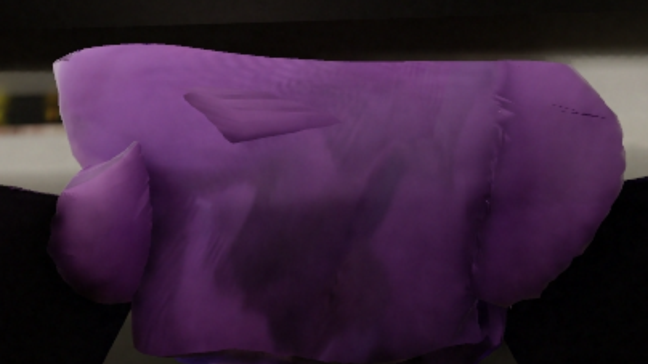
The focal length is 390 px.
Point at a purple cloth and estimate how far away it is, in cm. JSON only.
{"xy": [275, 225], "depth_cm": 5.6}
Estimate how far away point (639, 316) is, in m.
0.04
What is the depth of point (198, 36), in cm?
12.7
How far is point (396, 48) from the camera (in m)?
0.12
